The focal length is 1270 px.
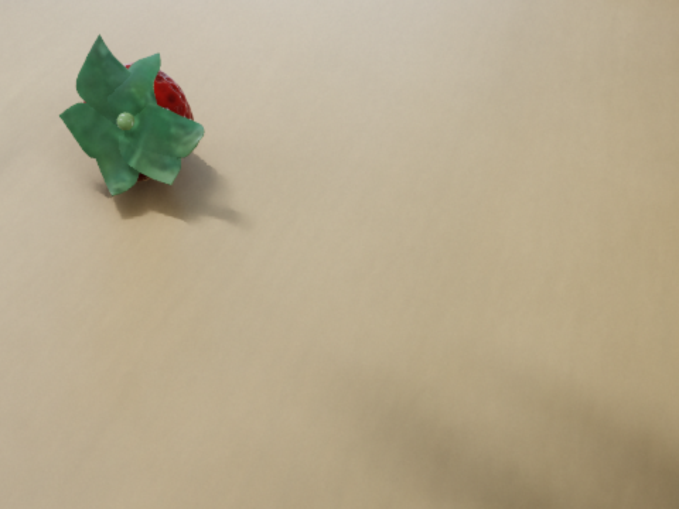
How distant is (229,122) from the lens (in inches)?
16.08

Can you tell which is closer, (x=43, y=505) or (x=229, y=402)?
(x=43, y=505)

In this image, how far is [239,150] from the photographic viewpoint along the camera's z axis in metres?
0.392

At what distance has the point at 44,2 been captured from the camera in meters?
0.493

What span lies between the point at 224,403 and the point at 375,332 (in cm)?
4.6

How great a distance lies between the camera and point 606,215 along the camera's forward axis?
36.6 cm

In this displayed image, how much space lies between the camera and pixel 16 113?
1.336 feet

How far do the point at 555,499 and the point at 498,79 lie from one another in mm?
215

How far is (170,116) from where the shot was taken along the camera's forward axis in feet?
1.164

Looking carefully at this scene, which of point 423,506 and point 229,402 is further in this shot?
point 229,402

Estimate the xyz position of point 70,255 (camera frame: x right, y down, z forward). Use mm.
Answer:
(-72, 0, 336)

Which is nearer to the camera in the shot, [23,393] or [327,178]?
[23,393]

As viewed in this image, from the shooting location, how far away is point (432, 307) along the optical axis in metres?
0.322

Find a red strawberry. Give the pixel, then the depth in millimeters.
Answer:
[135, 133], 356 millimeters

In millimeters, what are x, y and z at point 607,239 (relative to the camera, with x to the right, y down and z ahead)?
(75, -4, 355)

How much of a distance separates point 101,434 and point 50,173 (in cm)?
12.3

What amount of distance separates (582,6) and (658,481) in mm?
286

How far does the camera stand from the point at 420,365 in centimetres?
30.0
